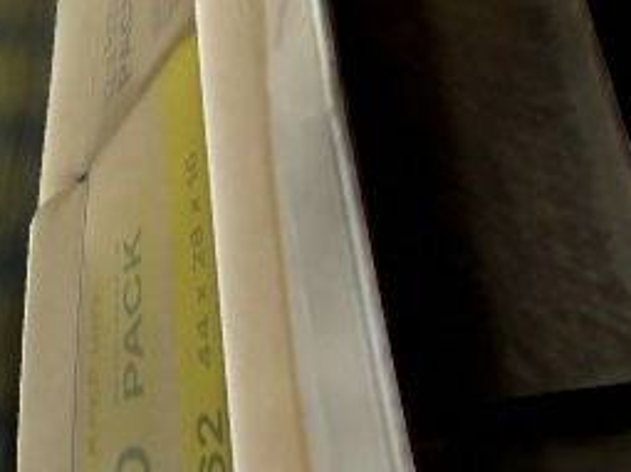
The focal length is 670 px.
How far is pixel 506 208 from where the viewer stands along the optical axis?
0.146 metres

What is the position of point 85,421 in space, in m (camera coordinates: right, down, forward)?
(-0.112, 0.088, 0.333)

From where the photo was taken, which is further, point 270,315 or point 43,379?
point 43,379

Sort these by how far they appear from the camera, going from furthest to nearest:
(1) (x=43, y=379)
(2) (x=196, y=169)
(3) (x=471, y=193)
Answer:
(1) (x=43, y=379), (2) (x=196, y=169), (3) (x=471, y=193)

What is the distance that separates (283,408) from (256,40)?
2.88 inches

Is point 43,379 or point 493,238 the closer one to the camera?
point 493,238

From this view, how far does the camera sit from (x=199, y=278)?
25.0 centimetres

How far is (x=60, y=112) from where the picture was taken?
47.0 centimetres

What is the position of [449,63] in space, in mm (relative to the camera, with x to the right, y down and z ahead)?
(33, -44, 163)

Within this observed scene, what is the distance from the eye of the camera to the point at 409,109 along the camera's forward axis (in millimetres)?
175

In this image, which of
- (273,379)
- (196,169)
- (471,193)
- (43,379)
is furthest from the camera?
(43,379)

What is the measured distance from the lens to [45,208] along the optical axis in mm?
422

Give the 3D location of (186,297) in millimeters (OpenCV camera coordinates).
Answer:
(-49, 22, 257)

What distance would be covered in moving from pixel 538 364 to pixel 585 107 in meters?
0.052

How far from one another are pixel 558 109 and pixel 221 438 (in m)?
0.153

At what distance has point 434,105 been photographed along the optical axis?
0.167m

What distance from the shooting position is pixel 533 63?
0.467ft

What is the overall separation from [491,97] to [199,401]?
152mm

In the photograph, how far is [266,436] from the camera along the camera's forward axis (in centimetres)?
13.7

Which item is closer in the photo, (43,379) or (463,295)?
(463,295)

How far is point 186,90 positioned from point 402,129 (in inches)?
4.99

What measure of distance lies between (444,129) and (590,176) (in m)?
0.042

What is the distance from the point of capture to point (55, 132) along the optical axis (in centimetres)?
47.7
